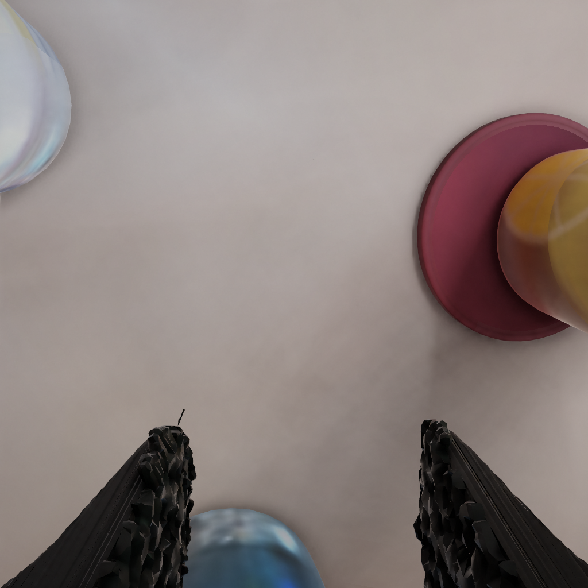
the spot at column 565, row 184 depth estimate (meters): 0.225
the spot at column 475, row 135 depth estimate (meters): 0.259
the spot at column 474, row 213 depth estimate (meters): 0.265
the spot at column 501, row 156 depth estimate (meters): 0.263
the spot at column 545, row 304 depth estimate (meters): 0.242
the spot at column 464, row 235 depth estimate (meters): 0.266
